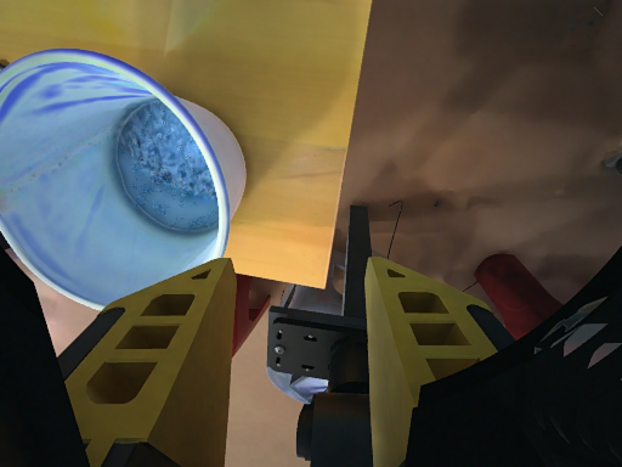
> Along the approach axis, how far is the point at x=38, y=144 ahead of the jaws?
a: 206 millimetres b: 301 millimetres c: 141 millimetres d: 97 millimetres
c: 141 millimetres
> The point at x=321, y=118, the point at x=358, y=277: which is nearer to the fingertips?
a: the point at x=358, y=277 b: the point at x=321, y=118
b: the point at x=321, y=118
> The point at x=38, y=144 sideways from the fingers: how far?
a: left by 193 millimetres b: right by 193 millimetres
a: left by 193 millimetres
